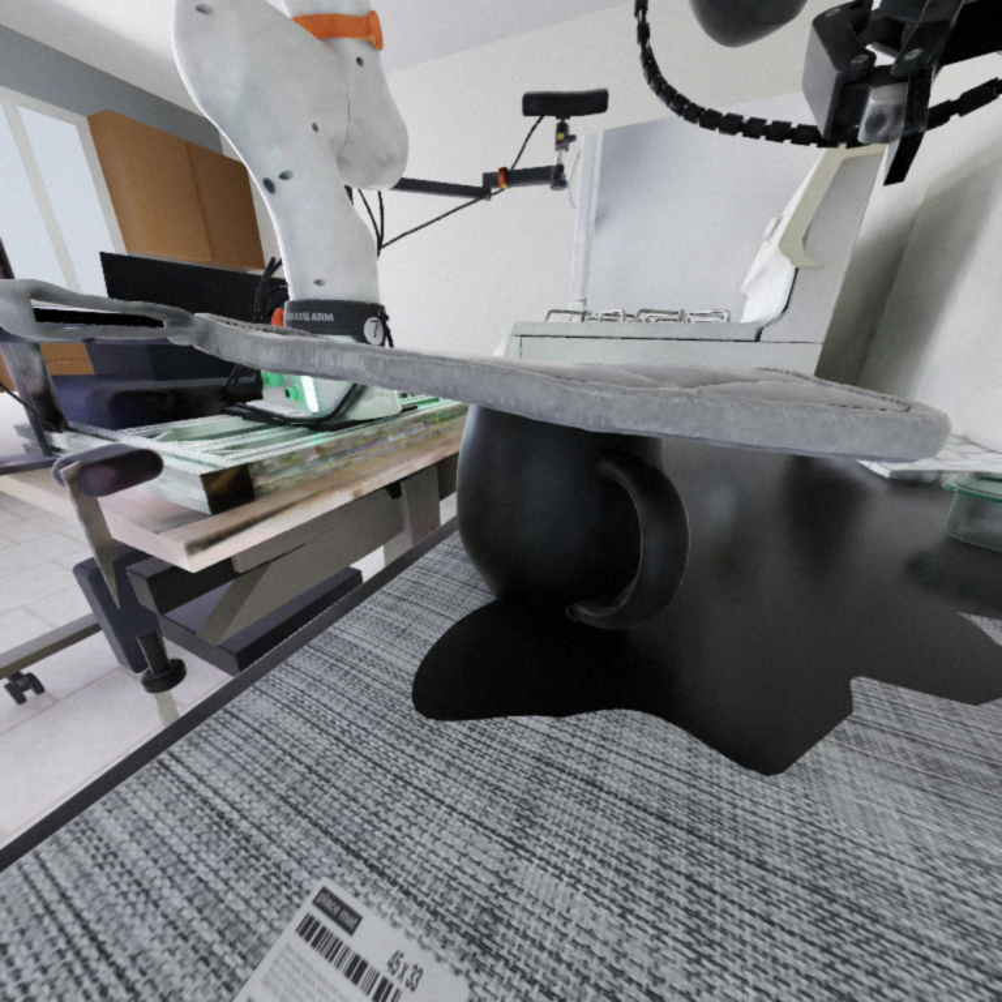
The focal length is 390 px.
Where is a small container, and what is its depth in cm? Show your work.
Location: (967, 513)
Endpoints: (971, 543), (982, 499)
Size in the image = √((982 − 971)² + (543 − 499)²) = 45 px
Real size ≈ 3.4 cm
Depth = focal length × real size ÷ size in the image = 390 × 3.4 ÷ 45 = 29.5 cm
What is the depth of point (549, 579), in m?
0.17
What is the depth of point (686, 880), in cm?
10.4
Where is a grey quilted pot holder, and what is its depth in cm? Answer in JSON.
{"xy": [688, 403], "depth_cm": 7.8}
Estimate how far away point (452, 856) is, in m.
0.11
